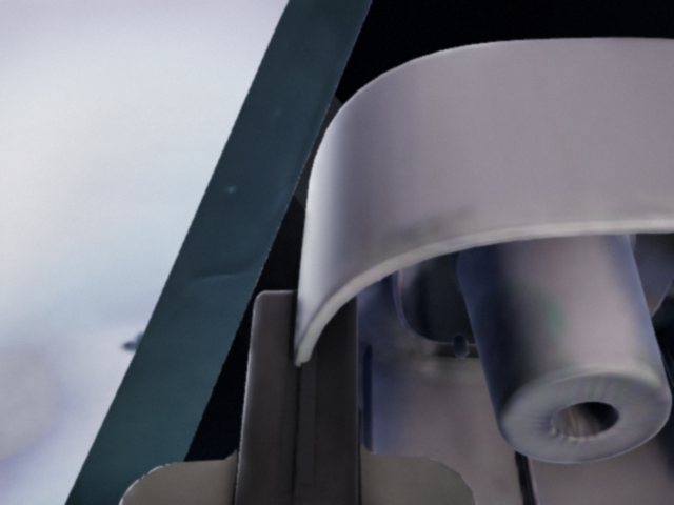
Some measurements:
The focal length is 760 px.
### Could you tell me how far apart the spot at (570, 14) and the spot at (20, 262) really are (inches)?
50.7

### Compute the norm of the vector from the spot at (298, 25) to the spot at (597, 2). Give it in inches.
49.8

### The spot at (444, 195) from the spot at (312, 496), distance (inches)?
1.4

